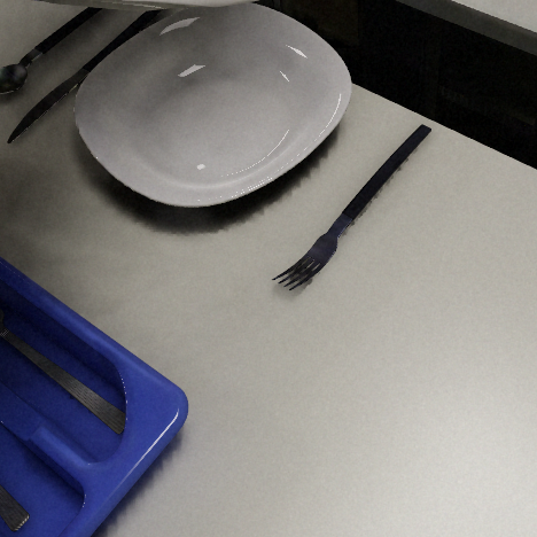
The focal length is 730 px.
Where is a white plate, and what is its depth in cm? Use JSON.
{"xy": [187, 75], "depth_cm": 65.8}
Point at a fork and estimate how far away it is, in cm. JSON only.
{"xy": [350, 213], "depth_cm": 55.9}
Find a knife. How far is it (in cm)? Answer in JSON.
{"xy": [31, 115], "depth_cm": 65.8}
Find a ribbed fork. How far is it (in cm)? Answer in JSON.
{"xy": [111, 414], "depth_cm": 49.8}
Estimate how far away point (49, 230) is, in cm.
59.1
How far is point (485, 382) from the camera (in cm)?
48.9
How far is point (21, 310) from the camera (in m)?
0.537
